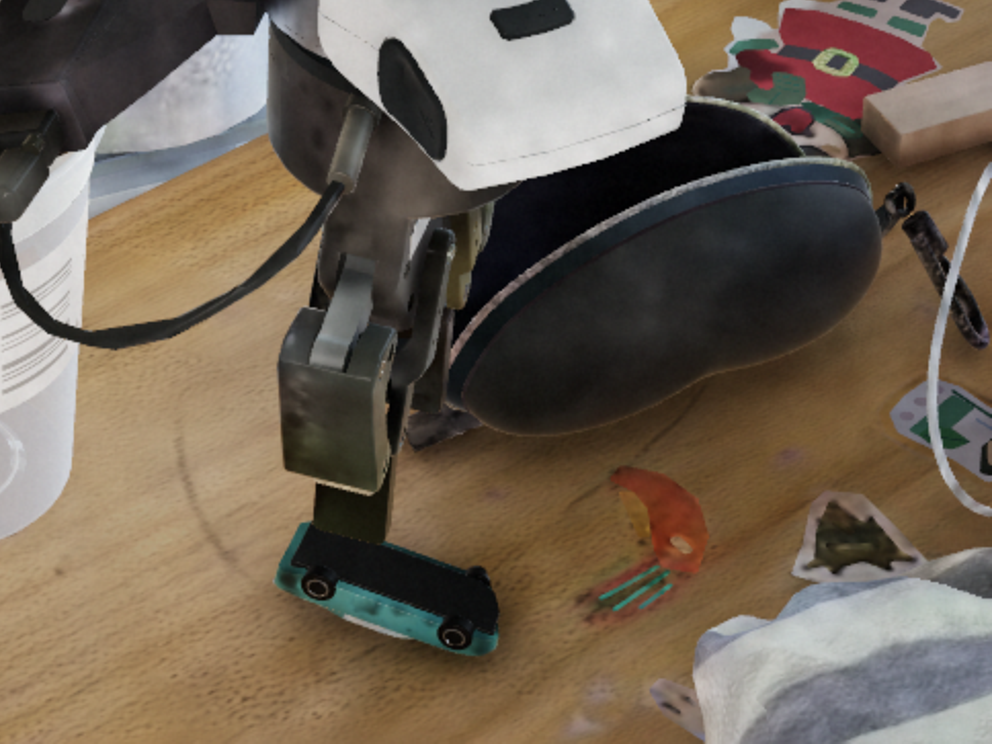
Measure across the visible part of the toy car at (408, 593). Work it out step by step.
True size ≈ 6.6 cm
Edges: (280, 559), (497, 617)
Apparent size = √((497 - 280)² + (617 - 559)²) = 225 px
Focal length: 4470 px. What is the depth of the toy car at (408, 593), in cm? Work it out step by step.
Distance from the camera = focal length · true size / apparent size = 4470 · 6.6 / 225 = 131.1 cm
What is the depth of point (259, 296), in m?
1.453
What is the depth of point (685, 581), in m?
1.345
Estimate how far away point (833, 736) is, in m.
1.211
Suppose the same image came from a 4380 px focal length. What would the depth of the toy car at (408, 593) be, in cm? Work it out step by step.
Distance from the camera = focal length · true size / apparent size = 4380 · 6.6 / 225 = 128.5 cm
